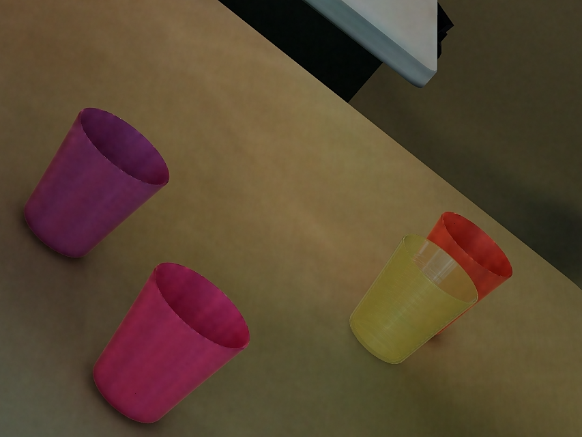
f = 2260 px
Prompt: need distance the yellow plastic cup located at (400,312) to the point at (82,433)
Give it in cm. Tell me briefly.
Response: 42 cm

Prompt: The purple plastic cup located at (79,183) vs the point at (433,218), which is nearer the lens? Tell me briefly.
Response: Pretty sure it's the purple plastic cup located at (79,183).

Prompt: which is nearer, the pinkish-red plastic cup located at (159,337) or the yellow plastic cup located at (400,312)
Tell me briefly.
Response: The nearer one is the pinkish-red plastic cup.

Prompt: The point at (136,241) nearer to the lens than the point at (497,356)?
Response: yes

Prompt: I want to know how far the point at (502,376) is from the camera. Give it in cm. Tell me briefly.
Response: I'd estimate 192 cm.

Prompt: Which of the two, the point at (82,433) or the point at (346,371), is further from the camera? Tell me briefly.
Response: The point at (346,371) is the farther one.

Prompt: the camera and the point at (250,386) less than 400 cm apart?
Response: yes

